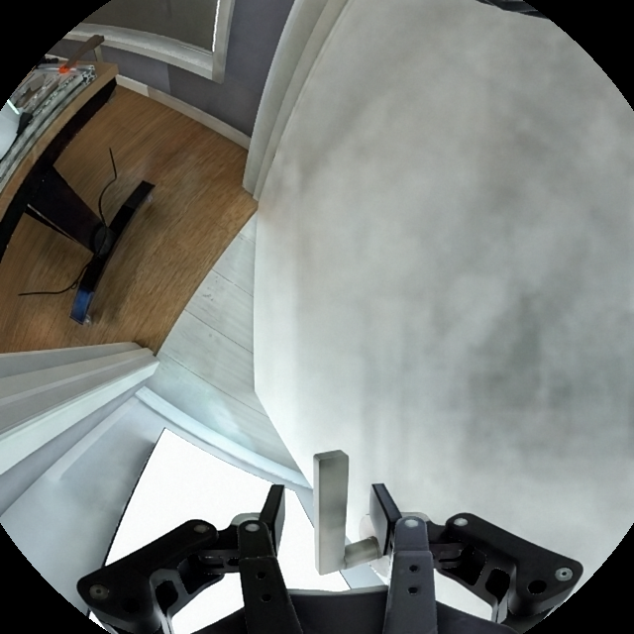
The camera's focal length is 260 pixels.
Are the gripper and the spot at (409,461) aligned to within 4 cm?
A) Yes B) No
B
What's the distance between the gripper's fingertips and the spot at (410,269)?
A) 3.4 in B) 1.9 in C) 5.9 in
C
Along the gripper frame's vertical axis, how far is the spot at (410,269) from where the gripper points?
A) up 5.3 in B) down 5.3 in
A
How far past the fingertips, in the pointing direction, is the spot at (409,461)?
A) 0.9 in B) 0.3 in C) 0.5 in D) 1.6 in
D
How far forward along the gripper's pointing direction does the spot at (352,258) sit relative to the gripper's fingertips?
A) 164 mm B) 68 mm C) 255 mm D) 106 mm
D
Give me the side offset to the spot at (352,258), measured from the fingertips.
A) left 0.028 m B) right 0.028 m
B
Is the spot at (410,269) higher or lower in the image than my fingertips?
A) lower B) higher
B
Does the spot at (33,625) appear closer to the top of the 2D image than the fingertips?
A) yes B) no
B
